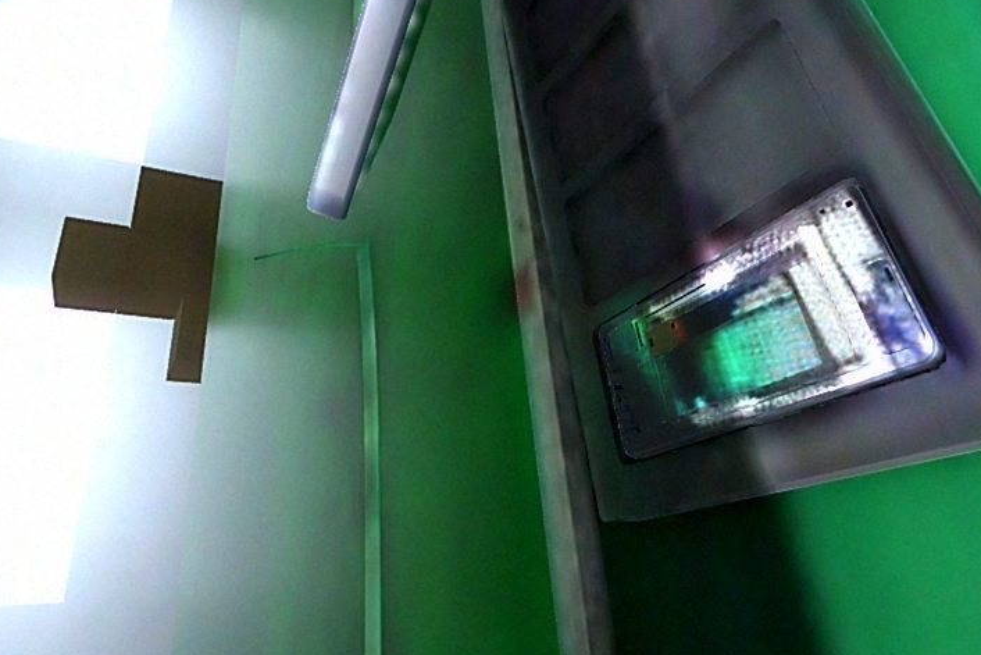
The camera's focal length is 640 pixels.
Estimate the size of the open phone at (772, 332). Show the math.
Real size ≈ 16.3 cm
Endpoints: (615, 411), (904, 267)
Size in pixels = √((904 - 615)² + (411 - 267)²) = 323 px
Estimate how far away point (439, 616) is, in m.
0.536
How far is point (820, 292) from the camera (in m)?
0.270
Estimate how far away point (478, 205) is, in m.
0.588
